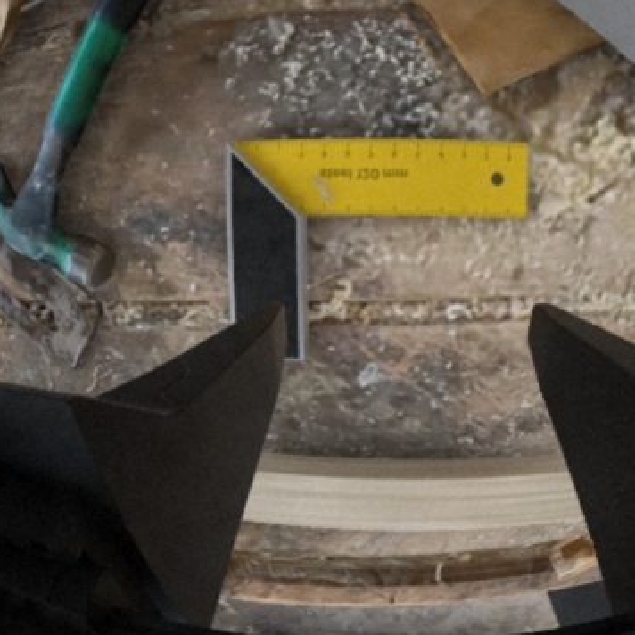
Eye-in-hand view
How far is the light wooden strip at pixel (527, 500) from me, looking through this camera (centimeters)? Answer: Approximately 21.4 cm.
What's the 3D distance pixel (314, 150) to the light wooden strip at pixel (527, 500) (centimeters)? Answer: Approximately 19.9 cm.
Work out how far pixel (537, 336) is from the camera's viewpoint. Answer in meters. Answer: Approximately 0.102 m.
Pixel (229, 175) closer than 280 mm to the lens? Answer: Yes.
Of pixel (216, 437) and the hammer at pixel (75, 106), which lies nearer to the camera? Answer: Pixel (216, 437).
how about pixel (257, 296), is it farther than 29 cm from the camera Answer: No.
